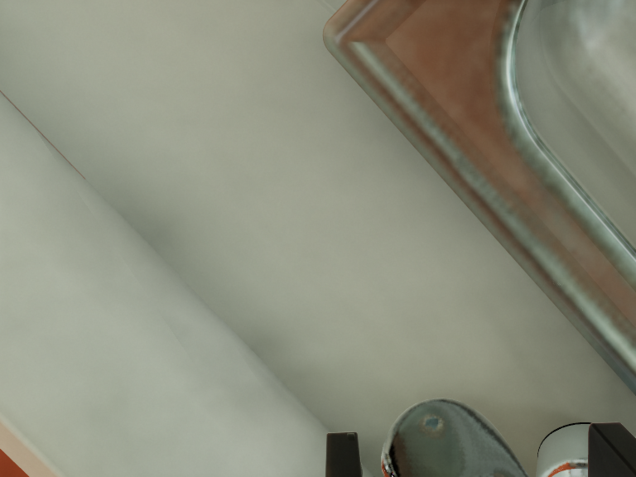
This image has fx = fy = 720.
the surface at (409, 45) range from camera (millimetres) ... 235
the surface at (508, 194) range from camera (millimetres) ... 246
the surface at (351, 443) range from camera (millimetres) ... 154
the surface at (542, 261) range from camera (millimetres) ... 251
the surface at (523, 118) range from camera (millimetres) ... 235
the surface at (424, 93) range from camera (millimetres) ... 240
